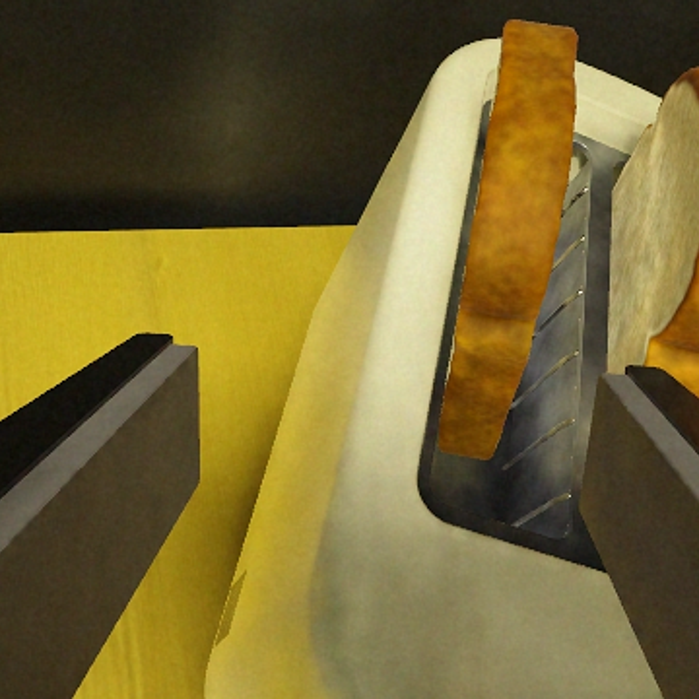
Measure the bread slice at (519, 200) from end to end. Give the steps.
Physical size ~ 11.0 cm
Endpoints: (478, 457), (548, 25)
Size in the image = sqrt((548 - 478)**2 + (457 - 25)**2) = 438 px
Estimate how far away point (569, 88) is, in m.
0.156
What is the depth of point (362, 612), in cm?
13.9
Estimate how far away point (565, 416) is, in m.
0.203
